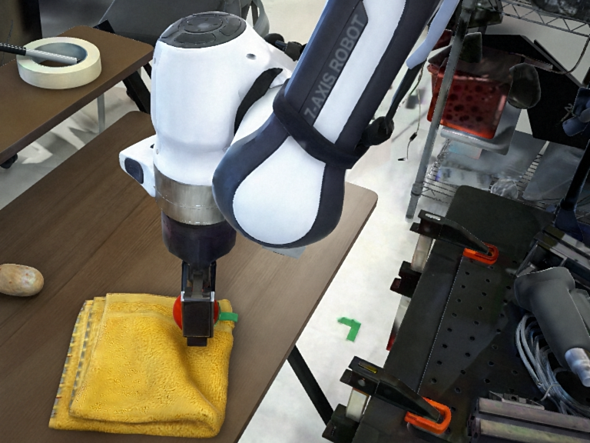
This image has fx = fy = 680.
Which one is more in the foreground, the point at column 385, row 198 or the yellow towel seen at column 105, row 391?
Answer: The yellow towel seen at column 105, row 391.
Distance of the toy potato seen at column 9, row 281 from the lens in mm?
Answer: 796 millimetres.
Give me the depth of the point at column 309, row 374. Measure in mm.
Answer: 1411 millimetres.
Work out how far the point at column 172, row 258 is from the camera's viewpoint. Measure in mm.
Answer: 897 millimetres.
